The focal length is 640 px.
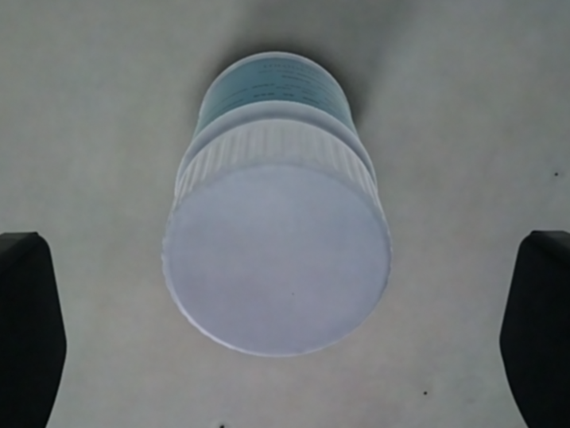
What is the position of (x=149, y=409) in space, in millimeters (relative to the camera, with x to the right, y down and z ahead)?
(-43, 62, 201)

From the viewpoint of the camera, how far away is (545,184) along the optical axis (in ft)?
0.559

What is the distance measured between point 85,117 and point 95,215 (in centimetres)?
2.7

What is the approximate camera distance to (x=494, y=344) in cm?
19.2

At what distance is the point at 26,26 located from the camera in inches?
5.90

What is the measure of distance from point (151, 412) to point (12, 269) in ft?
0.461

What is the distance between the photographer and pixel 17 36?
0.151m

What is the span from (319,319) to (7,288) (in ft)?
0.158

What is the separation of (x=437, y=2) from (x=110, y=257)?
0.108 meters

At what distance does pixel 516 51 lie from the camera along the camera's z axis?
155mm

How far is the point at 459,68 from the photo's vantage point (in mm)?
156

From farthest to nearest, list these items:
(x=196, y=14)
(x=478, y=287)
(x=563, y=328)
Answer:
(x=478, y=287) → (x=196, y=14) → (x=563, y=328)

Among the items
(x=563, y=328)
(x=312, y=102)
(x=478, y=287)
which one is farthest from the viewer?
(x=478, y=287)

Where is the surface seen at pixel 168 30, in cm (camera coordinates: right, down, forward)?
(-2.8, -4.4, 15.1)

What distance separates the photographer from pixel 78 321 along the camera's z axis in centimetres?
18.6

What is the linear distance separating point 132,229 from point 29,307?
0.316 feet

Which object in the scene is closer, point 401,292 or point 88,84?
point 88,84

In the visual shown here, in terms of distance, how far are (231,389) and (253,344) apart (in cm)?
10.1

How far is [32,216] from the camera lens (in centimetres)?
17.1

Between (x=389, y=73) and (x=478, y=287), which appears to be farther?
(x=478, y=287)

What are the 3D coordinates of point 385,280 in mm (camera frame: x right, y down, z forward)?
(15, 10, 99)

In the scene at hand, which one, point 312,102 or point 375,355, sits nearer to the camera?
point 312,102

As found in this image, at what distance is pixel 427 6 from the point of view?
5.91 inches
